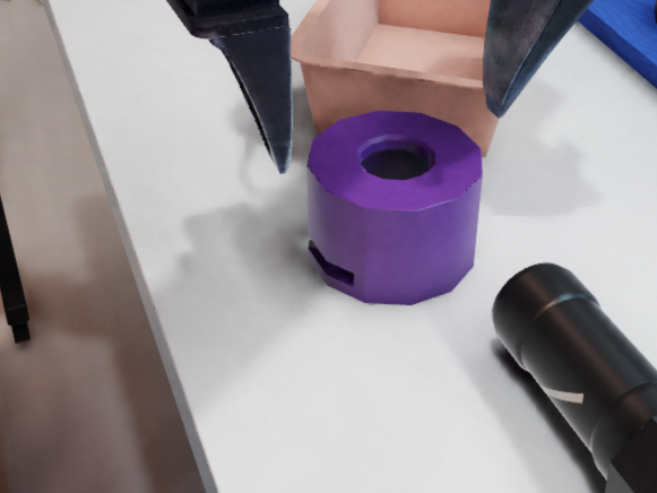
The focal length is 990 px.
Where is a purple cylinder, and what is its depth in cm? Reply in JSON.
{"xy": [416, 239], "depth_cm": 34.7}
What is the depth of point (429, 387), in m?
0.331
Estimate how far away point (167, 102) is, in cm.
47.6
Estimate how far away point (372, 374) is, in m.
0.335
